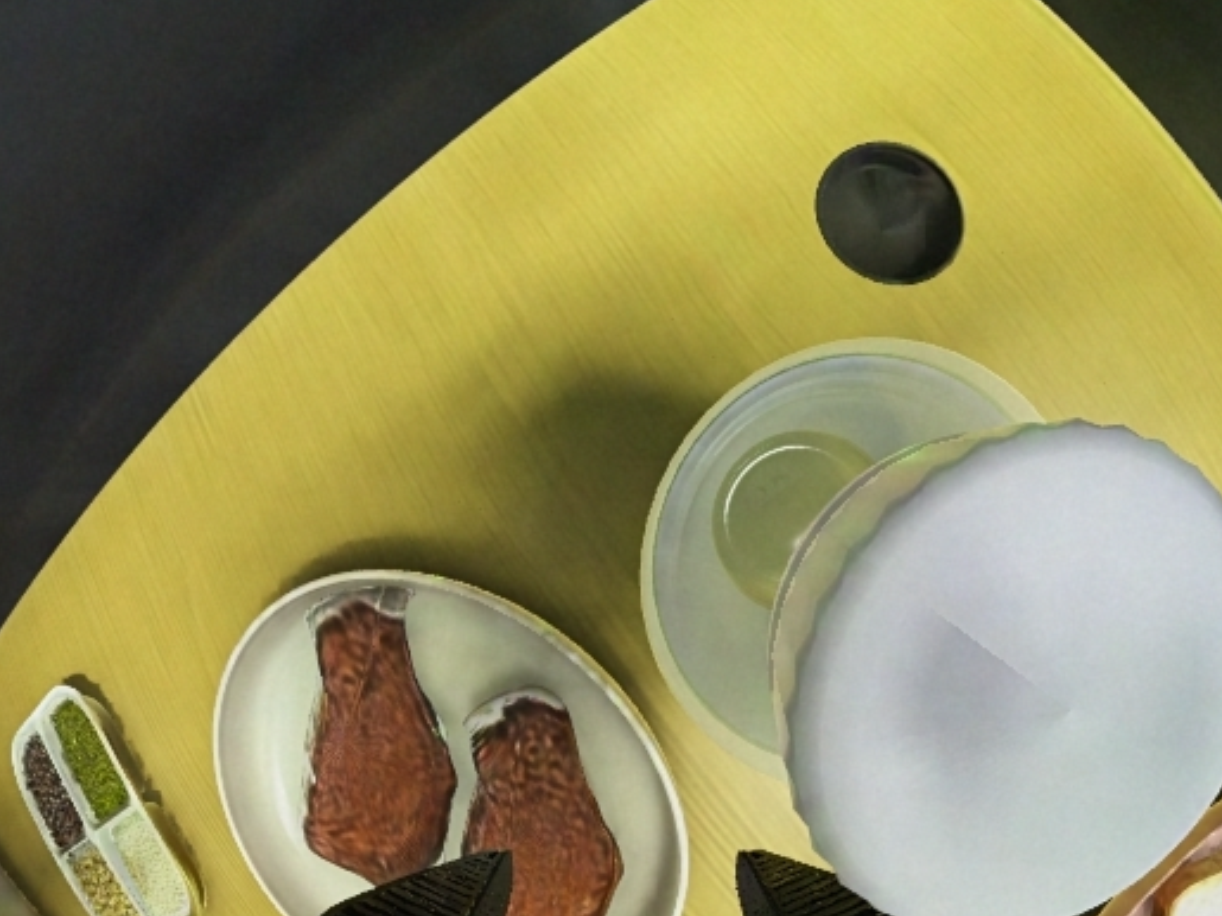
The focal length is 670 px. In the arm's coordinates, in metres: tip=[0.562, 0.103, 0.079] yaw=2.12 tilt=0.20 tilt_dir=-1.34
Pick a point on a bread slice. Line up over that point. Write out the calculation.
Bread slice: at (1194, 886)
Where the gripper would land: (662, 758)
Error right in the picture ≈ 0.234 m
Error up in the picture ≈ -0.096 m
Picture right, in the arm's axes = (cos(yaw), sin(yaw)) = (cos(2.12), sin(2.12)) = (-0.522, 0.853)
Picture up, in the arm's axes = (-sin(yaw), cos(yaw)) = (-0.853, -0.522)
Move = error right × picture right + error up × picture up = 0.234 × (-0.522, 0.853) + (-0.096) × (-0.853, -0.522) = (-0.040, 0.250) m
Goal = tip + move = (0.562, 0.103) + (-0.040, 0.250) = (0.522, 0.353) m
Length of the move = √((-0.040)² + 0.250²) = 0.253 m
Lined up before moving (within 0.02 m)? 0.253 ≥ 0.02, so no
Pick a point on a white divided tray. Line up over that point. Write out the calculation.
White divided tray: at (93, 713)
Where the gripper would land: (662, 758)
Error right in the picture ≈ -0.322 m
Error up in the picture ≈ -0.053 m (measured in the arm's xy plane; from this camera angle, the point appears above the landing spot)
Picture right, in the arm's axes = (cos(yaw), sin(yaw)) = (cos(2.12), sin(2.12)) = (-0.522, 0.853)
Picture up, in the arm's axes = (-sin(yaw), cos(yaw)) = (-0.853, -0.522)
Move = error right × picture right + error up × picture up = -0.322 × (-0.522, 0.853) + (-0.053) × (-0.853, -0.522) = (0.213, -0.247) m
Goal = tip + move = (0.562, 0.103) + (0.213, -0.247) = (0.775, -0.144) m
Length of the move = √(0.213² + (-0.247)²) = 0.326 m
Lined up before moving (within 0.02 m)? 0.326 ≥ 0.02, so no
